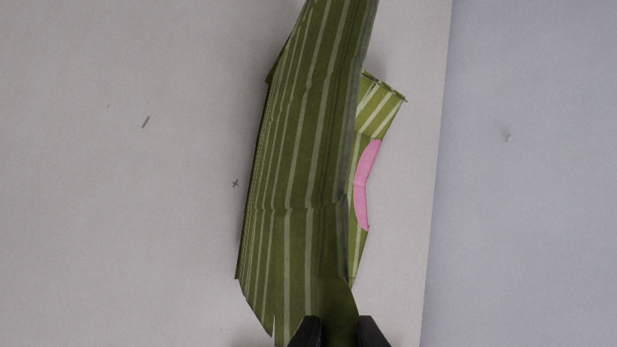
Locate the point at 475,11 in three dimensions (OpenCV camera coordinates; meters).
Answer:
(0.333, -0.319, 0.610)

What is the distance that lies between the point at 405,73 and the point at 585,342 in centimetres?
46.2

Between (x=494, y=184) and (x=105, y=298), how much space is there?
533 millimetres

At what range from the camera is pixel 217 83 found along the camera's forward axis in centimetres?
36.2

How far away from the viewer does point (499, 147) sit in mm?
501

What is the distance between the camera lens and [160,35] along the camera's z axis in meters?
0.333

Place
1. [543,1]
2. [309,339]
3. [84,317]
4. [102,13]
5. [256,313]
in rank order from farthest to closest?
[543,1], [102,13], [84,317], [256,313], [309,339]

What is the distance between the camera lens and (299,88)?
0.714 ft

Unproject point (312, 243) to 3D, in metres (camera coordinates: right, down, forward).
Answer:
(0.002, 0.033, 0.147)

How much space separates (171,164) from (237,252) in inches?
4.67

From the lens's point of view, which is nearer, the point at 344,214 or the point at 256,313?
the point at 344,214

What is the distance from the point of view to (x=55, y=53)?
0.933ft

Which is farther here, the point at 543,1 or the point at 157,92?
the point at 543,1

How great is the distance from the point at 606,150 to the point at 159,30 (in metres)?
0.552

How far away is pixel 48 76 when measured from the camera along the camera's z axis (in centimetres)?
28.1

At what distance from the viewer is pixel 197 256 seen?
334 mm

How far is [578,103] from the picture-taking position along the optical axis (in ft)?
1.395
